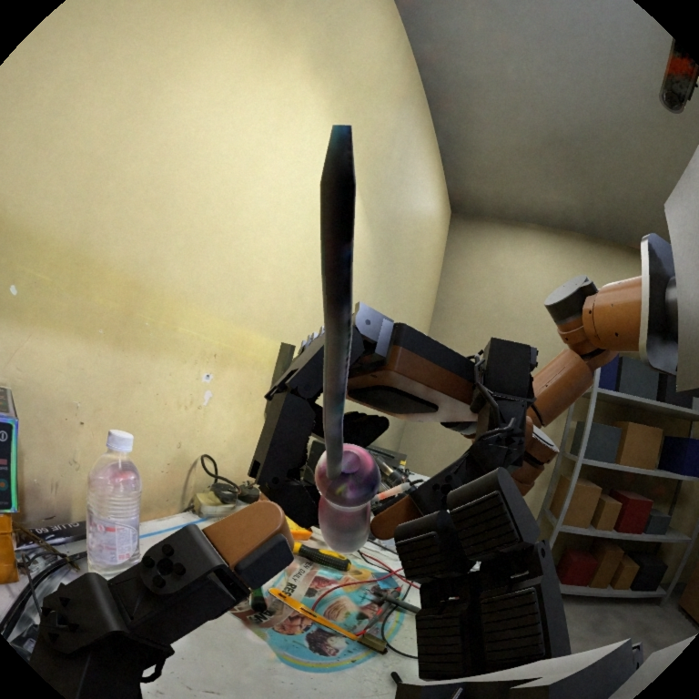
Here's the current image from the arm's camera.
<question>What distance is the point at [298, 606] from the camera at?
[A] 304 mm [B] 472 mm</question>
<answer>A</answer>
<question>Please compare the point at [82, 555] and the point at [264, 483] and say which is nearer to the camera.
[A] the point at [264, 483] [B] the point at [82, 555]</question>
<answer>A</answer>
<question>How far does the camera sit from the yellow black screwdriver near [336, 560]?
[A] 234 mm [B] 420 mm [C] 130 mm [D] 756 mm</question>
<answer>B</answer>
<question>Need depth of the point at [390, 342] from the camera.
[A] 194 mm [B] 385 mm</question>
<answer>A</answer>
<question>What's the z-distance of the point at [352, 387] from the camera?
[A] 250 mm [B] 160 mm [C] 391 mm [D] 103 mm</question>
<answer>A</answer>
